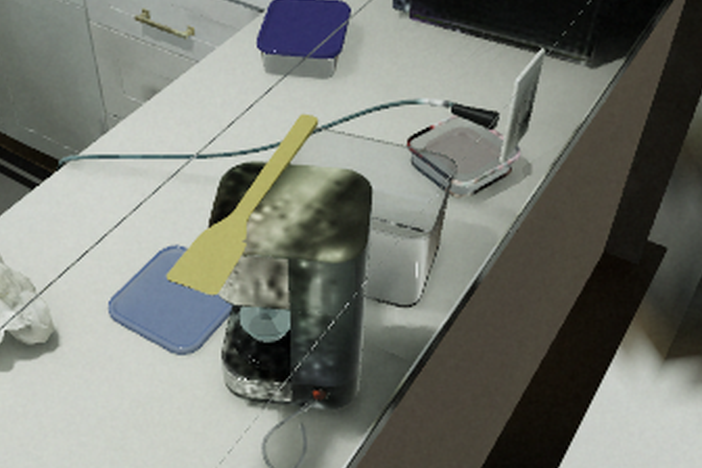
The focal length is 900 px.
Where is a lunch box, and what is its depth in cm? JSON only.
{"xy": [316, 67], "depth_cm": 154.8}
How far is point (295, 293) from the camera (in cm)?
94.2
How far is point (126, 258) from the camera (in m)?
1.268
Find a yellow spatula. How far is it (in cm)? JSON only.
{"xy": [205, 276], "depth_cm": 88.4}
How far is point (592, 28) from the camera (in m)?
1.524
